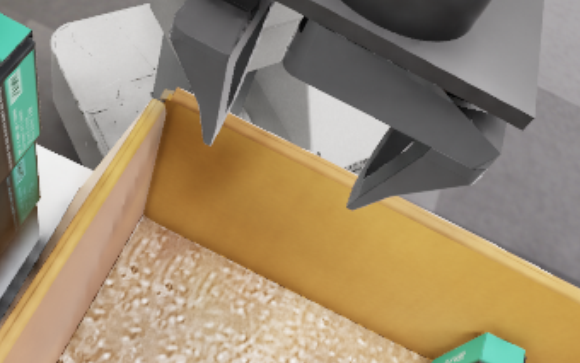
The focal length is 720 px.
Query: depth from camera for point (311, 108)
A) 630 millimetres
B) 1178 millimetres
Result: B
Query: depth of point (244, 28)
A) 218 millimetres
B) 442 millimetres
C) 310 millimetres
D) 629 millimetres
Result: A
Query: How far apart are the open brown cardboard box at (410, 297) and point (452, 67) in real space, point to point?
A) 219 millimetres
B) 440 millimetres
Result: B
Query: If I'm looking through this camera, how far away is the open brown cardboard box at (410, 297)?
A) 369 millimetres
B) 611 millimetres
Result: B
